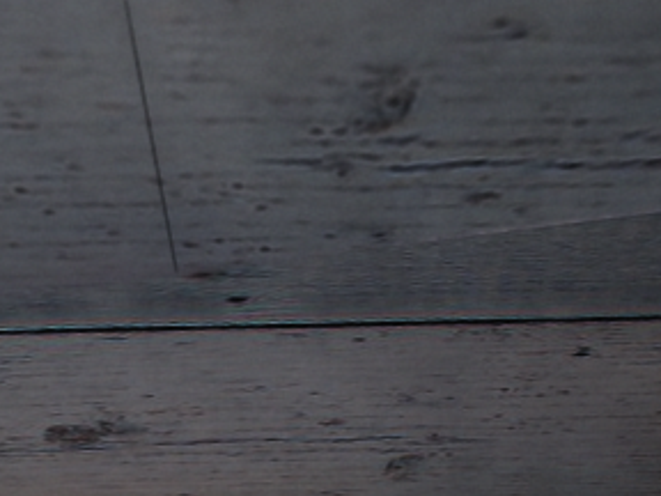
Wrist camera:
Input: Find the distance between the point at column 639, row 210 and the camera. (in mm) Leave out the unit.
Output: 221
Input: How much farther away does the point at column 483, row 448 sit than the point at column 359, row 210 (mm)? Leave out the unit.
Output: 82
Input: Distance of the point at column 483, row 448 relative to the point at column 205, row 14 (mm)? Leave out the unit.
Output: 156
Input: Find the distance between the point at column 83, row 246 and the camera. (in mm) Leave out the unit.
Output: 226
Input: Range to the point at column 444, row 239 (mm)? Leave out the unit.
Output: 227
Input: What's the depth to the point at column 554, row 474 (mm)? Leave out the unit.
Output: 314
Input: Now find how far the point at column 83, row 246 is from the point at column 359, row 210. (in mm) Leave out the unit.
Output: 50
